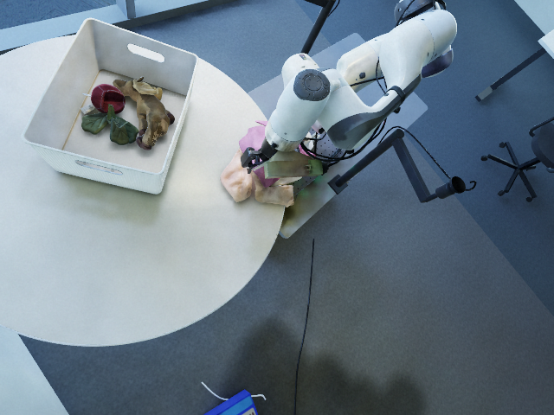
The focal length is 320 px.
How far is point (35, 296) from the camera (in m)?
0.70
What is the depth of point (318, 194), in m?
1.27
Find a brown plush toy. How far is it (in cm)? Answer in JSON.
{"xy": [154, 124], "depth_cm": 86.5}
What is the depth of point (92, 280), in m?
0.75
